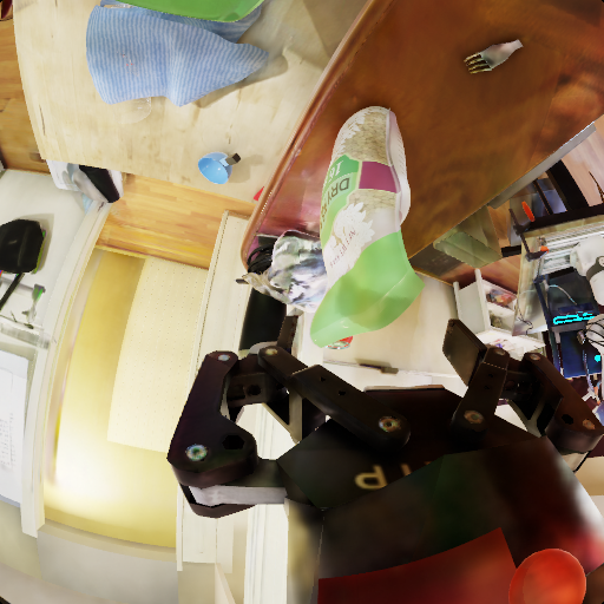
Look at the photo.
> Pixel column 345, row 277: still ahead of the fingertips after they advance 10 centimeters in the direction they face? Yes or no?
No.
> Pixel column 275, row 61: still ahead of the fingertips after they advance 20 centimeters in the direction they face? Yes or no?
Yes.
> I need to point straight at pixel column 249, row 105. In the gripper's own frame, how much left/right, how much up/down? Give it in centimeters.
left by 14.1, up by 22.5
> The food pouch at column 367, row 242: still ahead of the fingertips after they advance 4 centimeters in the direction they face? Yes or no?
No.
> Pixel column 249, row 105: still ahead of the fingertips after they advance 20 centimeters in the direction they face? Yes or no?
Yes.
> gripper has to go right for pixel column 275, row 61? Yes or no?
No.
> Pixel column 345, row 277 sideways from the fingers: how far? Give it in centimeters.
left by 1.3
